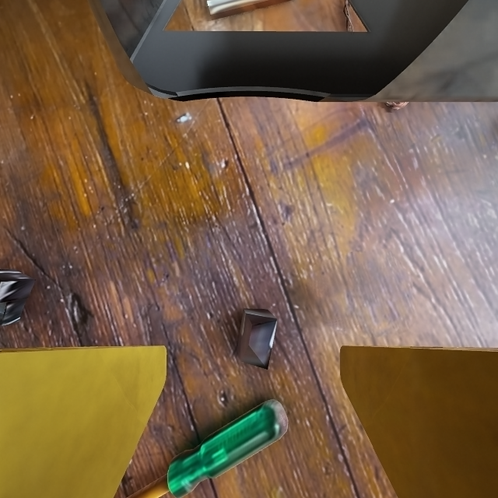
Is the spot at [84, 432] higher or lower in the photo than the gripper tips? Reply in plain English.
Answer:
In the photo, the spot at [84, 432] appears lower than the gripper tips.
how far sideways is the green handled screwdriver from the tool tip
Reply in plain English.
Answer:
Maybe 17 mm to the left.
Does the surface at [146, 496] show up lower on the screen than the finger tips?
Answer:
Yes.
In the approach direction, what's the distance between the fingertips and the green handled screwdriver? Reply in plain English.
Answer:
32 mm ahead.
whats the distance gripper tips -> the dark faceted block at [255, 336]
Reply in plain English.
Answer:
It measures 22 mm.
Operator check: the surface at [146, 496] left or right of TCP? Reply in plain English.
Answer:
Pretty sure it's left.
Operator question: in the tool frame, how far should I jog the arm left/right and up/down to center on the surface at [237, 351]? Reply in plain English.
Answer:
It's 9 mm to the left and 15 mm down in the gripper's frame.
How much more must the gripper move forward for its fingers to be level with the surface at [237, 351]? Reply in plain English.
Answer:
46 mm forward.
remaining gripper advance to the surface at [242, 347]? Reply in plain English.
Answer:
About 34 mm.
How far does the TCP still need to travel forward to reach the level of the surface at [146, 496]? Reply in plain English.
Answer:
Approx. 38 mm.
